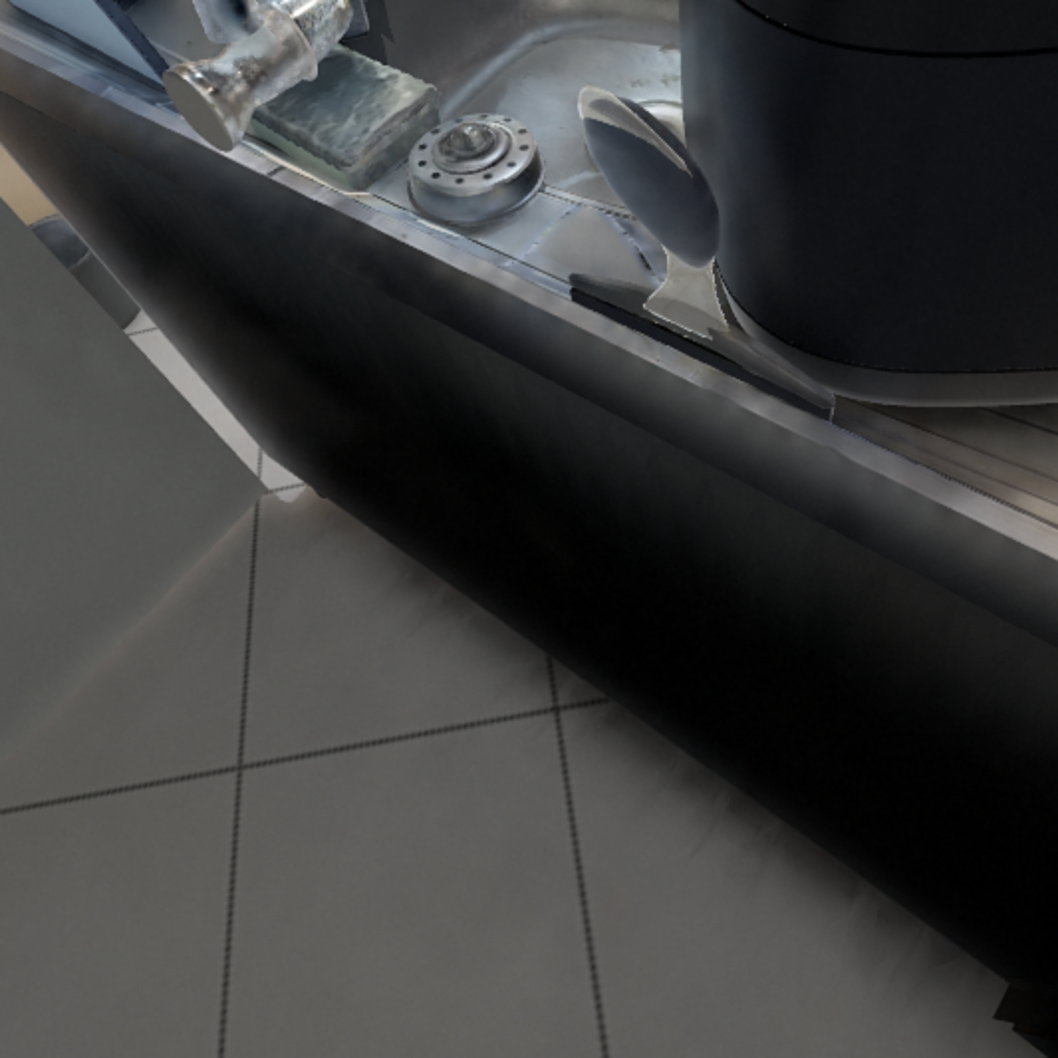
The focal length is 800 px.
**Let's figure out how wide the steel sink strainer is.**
3 in

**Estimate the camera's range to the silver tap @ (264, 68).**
14 in

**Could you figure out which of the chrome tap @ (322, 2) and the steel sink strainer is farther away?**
The steel sink strainer

